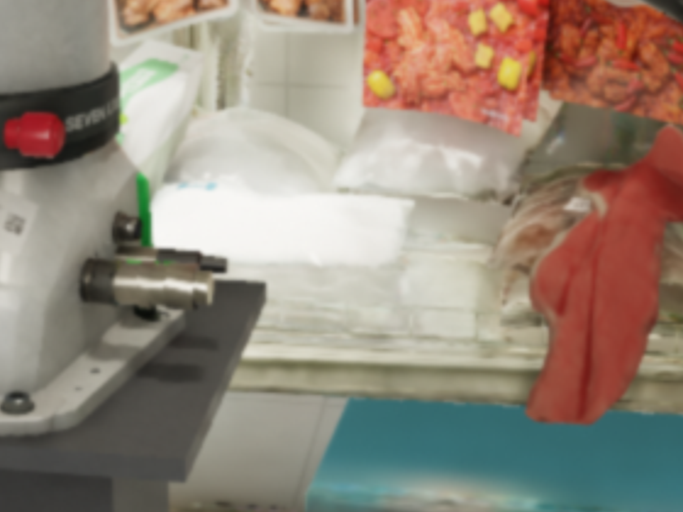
Find the real distance, not the image one, between the red cloth seen at <593, 310> and the shelf seen at <306, 357>.
[A] 0.15 m
[B] 0.22 m
[C] 0.32 m
=> [B]
Tell me the distance from the viewpoint to the red cloth seen at <593, 310>.
[A] 2.66 m
[B] 0.64 m
[C] 1.30 m
[D] 5.43 m
=> [C]
What's the distance between the point at <679, 35> and the point at <608, 245>?
[A] 0.12 m
[B] 0.22 m
=> [B]
Guess how far the shelf seen at <306, 357> is from the lens.
[A] 1.35 m
[B] 0.81 m
=> [A]
At what distance from the camera does the point at <418, 162> appear?
[A] 0.70 m
[B] 3.13 m
[C] 6.61 m
[D] 1.48 m
=> [D]
What is the true 3D distance from the red tomato soup base packet seen at <462, 37> to the point at <367, 242>?
[A] 0.17 m
[B] 0.29 m
=> [A]
depth from camera for the red tomato soup base packet seen at <462, 37>
[A] 2.28 m
[B] 0.82 m
[C] 0.50 m
[D] 1.37 m
=> [D]
